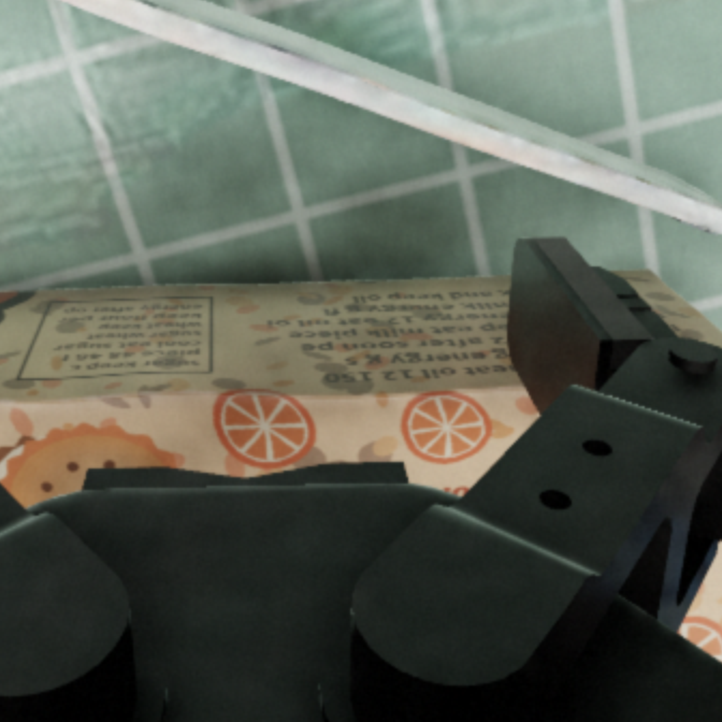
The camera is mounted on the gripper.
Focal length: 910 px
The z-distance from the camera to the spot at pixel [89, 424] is 0.166 m.
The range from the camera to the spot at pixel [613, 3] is 0.189 m.
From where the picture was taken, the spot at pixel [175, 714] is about 0.065 m away.
